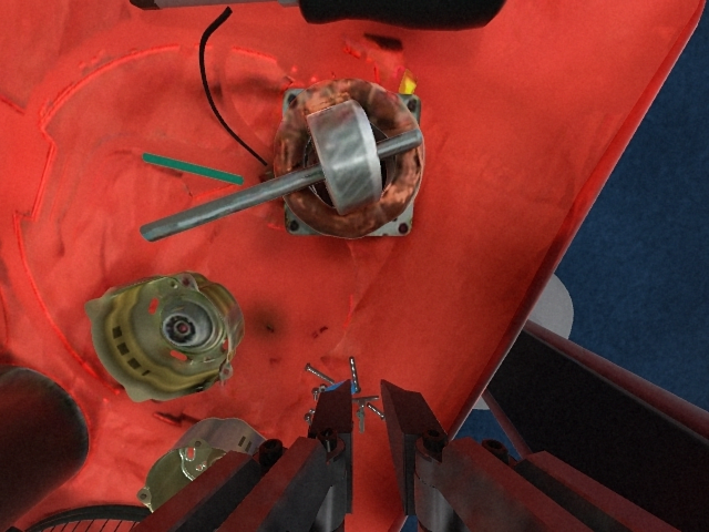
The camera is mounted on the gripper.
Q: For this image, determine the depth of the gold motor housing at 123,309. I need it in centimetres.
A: 14.8
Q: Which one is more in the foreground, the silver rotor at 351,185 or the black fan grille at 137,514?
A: silver rotor
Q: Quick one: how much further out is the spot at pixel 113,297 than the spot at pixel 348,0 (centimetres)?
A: 2.6
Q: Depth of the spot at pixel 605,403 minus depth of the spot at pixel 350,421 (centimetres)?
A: 22.0
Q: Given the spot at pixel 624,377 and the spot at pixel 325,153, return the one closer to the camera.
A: spot at pixel 325,153
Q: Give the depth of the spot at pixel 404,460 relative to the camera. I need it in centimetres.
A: 6.2
